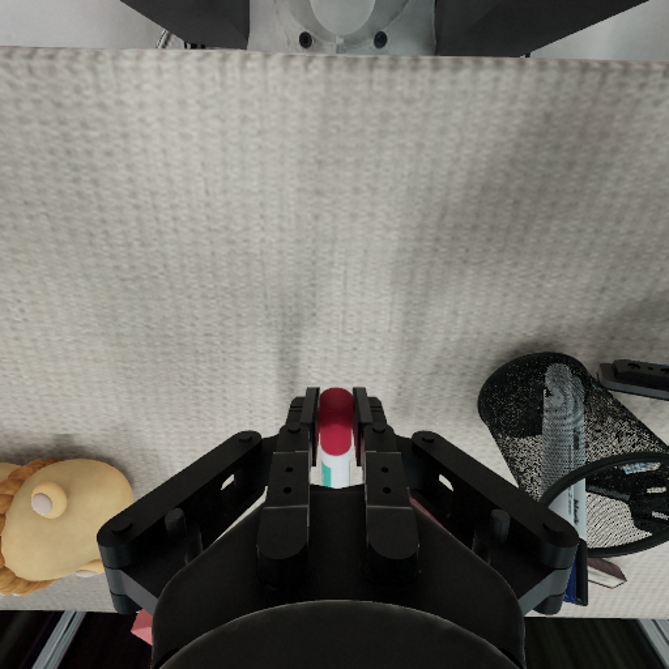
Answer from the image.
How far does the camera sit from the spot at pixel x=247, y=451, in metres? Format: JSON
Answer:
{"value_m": 0.128}
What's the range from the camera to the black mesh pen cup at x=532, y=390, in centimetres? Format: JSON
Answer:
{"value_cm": 23.5}
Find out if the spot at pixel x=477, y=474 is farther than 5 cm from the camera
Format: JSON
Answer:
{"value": true}
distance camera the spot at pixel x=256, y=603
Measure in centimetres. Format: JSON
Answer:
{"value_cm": 7.8}
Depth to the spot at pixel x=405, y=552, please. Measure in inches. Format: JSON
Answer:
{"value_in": 3.2}
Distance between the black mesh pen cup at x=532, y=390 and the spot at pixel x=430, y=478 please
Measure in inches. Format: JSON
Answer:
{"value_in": 5.5}
